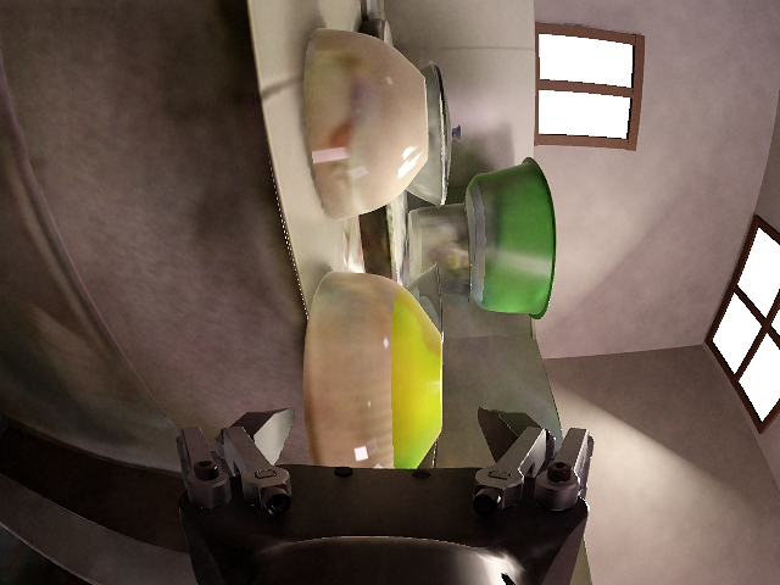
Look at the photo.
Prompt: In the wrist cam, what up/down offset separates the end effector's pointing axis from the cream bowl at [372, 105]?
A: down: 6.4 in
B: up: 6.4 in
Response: B

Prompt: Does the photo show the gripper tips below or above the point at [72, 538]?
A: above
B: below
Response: A

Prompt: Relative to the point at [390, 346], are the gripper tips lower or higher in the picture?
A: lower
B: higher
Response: A

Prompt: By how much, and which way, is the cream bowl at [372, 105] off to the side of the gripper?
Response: Left: 0.3 in.

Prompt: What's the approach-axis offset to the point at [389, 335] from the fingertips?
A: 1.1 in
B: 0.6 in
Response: B

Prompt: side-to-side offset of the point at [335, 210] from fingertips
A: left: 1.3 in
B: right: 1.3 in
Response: A

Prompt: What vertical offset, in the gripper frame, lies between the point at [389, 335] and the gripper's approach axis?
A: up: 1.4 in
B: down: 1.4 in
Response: A

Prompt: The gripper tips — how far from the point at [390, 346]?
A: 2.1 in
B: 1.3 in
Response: B

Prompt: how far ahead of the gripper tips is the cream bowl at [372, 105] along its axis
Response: 0.5 in.

